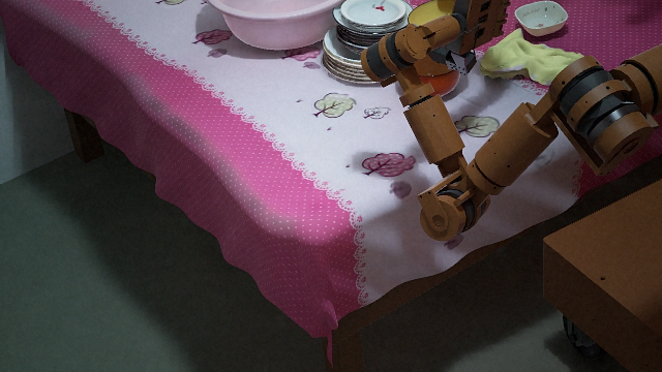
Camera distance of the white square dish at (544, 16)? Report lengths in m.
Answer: 2.92
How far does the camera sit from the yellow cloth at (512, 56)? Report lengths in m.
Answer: 2.78
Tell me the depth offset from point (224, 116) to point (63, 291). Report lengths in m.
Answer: 0.47
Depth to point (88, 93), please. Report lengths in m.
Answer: 3.13
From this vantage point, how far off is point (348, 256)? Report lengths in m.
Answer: 2.49
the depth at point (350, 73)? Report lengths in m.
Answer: 2.83
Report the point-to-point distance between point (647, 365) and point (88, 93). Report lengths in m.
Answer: 1.43
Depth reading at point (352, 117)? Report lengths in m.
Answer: 2.69
